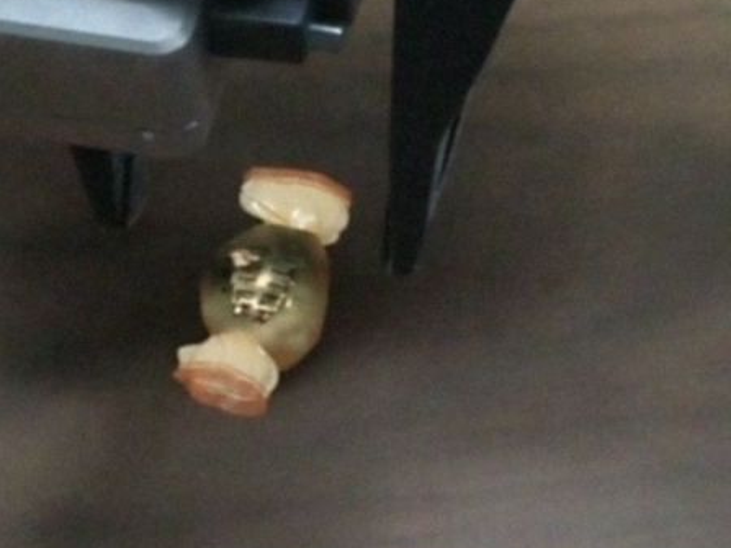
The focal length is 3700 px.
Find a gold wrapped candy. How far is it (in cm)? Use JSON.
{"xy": [262, 332], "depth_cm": 61.3}
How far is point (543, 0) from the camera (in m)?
0.687
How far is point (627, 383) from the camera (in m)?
0.620
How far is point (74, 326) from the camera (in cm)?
63.6
